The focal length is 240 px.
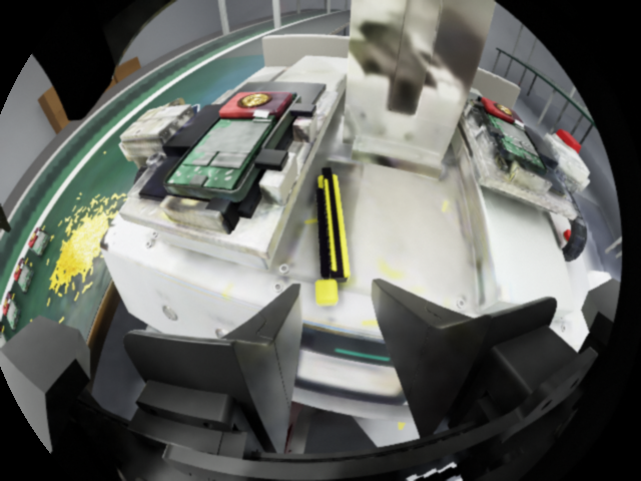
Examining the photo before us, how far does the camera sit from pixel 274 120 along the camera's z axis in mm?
140

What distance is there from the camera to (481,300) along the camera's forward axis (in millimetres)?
160

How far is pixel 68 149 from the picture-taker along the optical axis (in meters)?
0.47

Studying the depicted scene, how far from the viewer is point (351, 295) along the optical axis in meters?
0.17

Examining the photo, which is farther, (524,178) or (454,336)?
(524,178)

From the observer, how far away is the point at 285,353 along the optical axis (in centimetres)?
6.9

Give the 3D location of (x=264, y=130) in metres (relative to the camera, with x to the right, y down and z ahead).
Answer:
(-0.034, -0.067, 0.133)

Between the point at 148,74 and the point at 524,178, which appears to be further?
the point at 148,74

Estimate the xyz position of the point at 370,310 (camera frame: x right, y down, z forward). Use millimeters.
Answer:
(36, 51, 166)

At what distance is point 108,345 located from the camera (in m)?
0.85

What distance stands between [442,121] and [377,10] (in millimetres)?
133

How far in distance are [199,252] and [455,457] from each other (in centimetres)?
21.1

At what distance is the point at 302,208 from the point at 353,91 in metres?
0.13

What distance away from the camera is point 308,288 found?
175mm

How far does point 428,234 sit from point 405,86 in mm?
151

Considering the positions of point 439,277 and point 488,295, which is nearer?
point 488,295

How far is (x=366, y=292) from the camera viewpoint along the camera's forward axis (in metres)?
0.17
